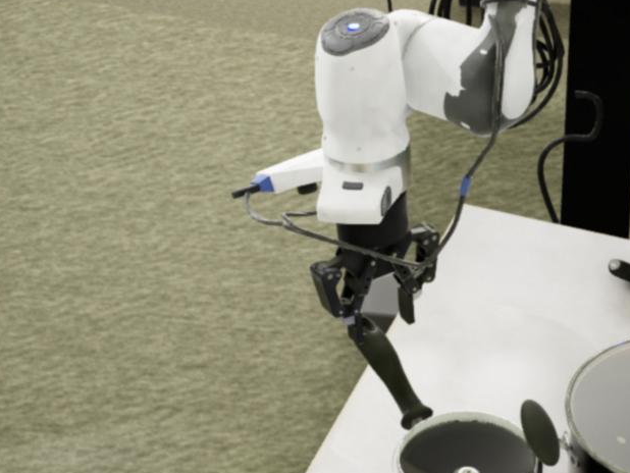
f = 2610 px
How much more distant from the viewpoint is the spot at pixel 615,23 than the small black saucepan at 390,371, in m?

0.45 meters

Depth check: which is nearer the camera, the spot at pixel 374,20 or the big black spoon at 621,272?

The spot at pixel 374,20

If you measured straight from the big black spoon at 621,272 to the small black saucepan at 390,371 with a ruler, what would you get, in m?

0.38 meters

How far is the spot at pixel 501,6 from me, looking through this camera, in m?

2.54 meters

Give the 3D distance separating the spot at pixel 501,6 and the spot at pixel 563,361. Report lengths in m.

0.49 meters

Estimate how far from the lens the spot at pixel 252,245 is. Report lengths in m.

3.78 meters

